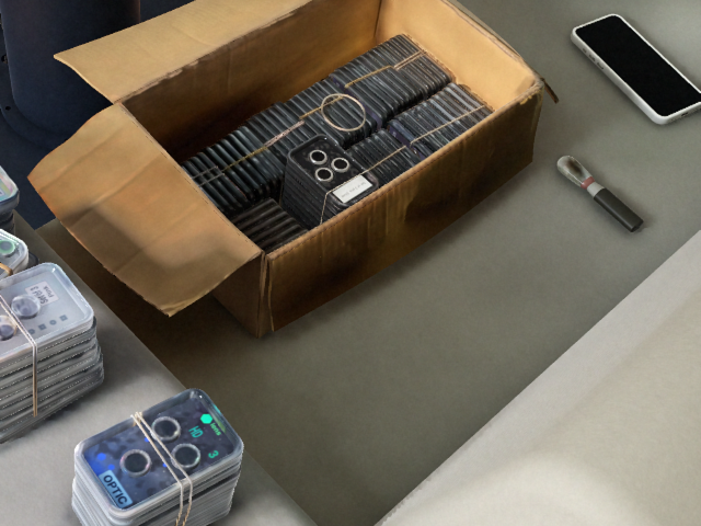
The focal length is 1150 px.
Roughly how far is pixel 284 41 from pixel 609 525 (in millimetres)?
758

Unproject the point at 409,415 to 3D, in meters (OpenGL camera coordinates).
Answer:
(0.053, -0.139, -1.043)

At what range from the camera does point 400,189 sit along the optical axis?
105.6 cm

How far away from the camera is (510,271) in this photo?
3.803 ft

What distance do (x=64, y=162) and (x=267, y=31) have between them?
0.820 feet

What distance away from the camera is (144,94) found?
3.484 ft

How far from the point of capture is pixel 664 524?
51.8cm

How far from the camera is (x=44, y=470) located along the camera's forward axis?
70.4 cm

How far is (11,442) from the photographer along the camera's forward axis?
71.2cm

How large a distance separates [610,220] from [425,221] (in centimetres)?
22.9

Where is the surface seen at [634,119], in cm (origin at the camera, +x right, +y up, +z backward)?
(32.6, 16.4, -131.6)

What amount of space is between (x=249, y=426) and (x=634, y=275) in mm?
435

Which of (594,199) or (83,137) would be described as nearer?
(83,137)

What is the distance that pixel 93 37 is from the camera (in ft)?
4.15

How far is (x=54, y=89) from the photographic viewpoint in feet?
4.32

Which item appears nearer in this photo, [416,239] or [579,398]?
[579,398]

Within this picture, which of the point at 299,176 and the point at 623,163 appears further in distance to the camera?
the point at 623,163
